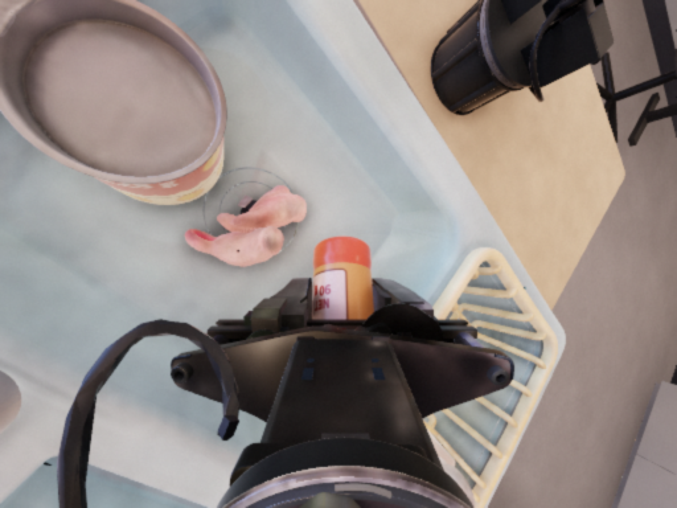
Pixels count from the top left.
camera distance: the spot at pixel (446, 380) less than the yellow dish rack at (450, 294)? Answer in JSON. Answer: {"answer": true}
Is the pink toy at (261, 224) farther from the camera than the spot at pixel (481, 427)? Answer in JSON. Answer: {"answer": false}
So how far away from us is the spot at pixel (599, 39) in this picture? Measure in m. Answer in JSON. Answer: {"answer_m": 0.198}
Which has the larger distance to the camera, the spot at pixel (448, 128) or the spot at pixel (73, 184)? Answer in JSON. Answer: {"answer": "spot at pixel (448, 128)"}
